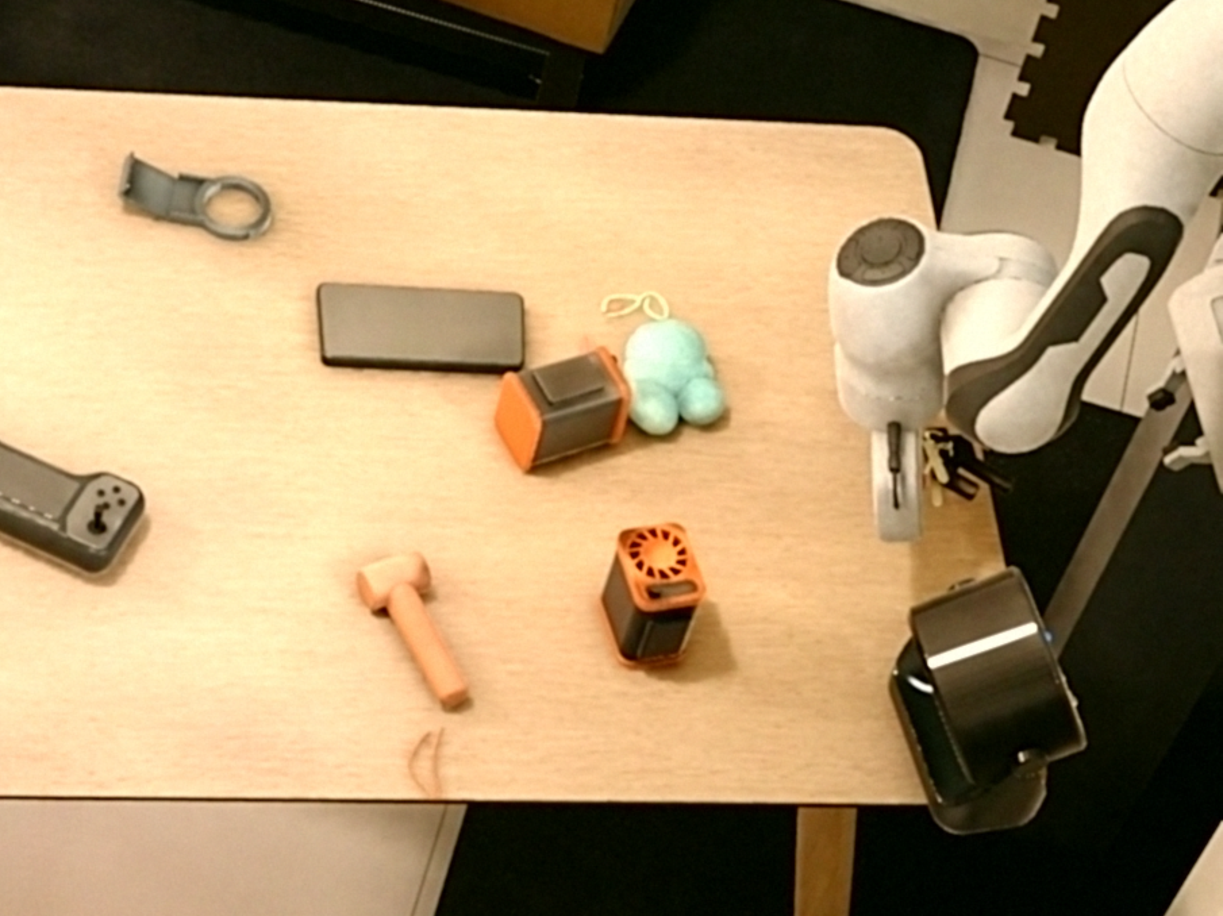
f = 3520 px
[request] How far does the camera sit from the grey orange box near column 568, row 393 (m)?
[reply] 2.86 m.
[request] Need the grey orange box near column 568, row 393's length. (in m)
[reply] 0.12 m.
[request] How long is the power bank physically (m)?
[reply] 0.18 m.
